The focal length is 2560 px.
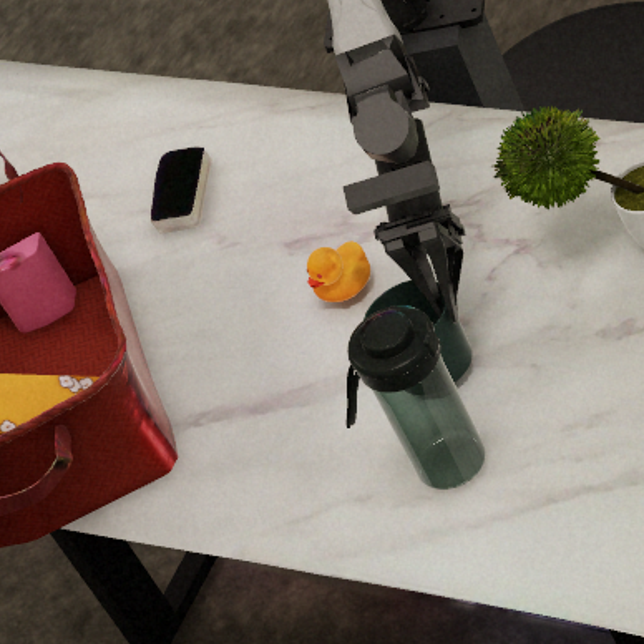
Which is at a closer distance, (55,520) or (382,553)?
(382,553)

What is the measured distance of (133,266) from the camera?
2.955m

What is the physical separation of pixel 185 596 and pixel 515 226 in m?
1.005

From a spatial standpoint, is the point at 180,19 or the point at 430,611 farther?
the point at 180,19

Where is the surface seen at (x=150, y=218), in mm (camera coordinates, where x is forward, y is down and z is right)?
(2999, -122, -201)

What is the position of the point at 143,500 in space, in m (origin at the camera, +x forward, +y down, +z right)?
(2.707, 0.189, -0.189)

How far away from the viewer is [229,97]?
10.170 ft

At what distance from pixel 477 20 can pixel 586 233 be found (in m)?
0.405

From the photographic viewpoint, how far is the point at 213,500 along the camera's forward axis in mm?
2672

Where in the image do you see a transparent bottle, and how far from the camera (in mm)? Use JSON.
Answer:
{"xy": [439, 435], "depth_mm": 2504}

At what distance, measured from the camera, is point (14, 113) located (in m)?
3.221

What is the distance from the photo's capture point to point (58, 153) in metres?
3.137

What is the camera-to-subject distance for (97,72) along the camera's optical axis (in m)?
3.239

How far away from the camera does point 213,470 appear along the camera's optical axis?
270.0cm

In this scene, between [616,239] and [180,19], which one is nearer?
[616,239]

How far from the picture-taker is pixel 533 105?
3679mm

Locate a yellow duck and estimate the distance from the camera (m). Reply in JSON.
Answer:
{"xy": [336, 266], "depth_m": 2.755}

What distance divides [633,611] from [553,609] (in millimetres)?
79

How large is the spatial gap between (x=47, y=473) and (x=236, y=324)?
0.366 metres
